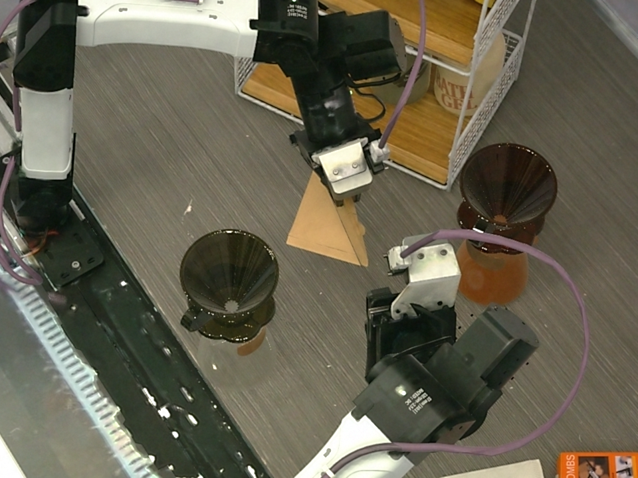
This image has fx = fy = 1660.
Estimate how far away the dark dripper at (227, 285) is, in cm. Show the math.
True span ~ 12.2 cm
Edge pixels: (222, 339), (233, 229)
Span in pixels = sqrt((233 - 222)**2 + (339 - 229)**2) = 111 px
Depth = focal length * true span / span in pixels = 1660 * 12.2 / 111 = 182.5 cm
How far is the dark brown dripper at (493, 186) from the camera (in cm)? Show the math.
True span ~ 10.5 cm
Edge pixels: (459, 178), (554, 202)
Span in pixels = sqrt((554 - 459)**2 + (202 - 178)**2) = 98 px
Depth = focal length * true span / span in pixels = 1660 * 10.5 / 98 = 177.9 cm
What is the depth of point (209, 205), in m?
2.052
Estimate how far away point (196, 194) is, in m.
2.061
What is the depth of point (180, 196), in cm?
206.0
